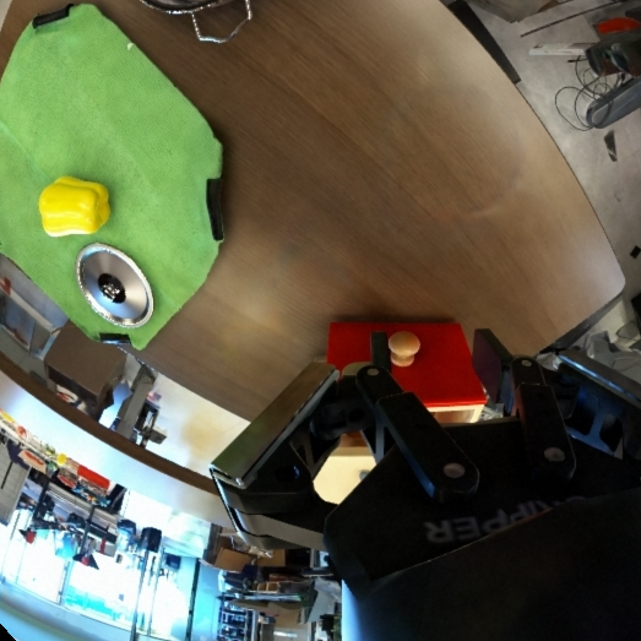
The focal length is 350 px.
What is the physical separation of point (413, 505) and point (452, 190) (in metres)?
0.212

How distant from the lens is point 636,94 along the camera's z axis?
0.516m

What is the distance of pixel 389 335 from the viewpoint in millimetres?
279

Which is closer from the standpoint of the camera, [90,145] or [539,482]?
[539,482]

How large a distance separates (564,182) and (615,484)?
23.0 cm

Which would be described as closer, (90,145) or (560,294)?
(90,145)

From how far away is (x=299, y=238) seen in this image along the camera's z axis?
25.6cm

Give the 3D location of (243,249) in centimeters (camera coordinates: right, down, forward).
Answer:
(-6.2, -5.5, 26.7)

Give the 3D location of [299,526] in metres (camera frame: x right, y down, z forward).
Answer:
(-0.007, 0.048, 0.071)

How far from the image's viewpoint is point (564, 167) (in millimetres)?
188

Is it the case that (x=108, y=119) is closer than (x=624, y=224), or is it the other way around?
(x=108, y=119)

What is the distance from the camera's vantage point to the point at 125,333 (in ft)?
1.136

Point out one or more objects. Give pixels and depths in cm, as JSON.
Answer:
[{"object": "yellow pepper", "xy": [56, 207], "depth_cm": 20.2}, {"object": "silver pot lid", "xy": [110, 288], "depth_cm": 28.7}, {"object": "green towel", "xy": [107, 117], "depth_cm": 19.5}]

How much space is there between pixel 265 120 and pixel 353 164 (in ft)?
0.220

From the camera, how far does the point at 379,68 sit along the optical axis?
0.551 ft

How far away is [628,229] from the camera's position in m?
0.833

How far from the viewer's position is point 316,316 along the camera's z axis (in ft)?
1.006

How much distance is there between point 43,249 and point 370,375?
367 mm
